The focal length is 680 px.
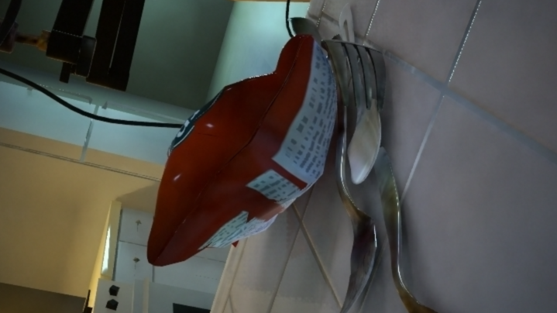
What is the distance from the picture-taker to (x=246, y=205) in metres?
0.345

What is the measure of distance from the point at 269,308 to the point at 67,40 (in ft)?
0.962

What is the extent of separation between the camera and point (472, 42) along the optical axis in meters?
0.255

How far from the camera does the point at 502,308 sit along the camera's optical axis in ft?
0.658

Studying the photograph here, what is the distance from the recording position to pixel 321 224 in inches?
14.41

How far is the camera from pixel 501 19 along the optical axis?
239mm

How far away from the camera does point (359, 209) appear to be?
0.308m

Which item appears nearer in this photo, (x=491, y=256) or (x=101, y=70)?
(x=491, y=256)

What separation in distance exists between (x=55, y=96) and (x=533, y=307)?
52.8 cm

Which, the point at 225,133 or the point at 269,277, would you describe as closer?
the point at 225,133

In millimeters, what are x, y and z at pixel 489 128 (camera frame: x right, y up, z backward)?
(71, 9, -230)

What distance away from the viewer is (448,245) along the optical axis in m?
0.238

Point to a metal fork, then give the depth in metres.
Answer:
(369, 245), 0.291 metres

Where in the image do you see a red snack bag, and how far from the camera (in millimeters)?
(207,192), 342 millimeters

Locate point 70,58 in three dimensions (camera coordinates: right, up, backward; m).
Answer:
(-0.173, 0.082, -0.570)

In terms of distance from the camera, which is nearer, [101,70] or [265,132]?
[265,132]

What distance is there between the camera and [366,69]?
1.040ft

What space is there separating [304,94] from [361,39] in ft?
0.180

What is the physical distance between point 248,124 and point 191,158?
0.034 meters
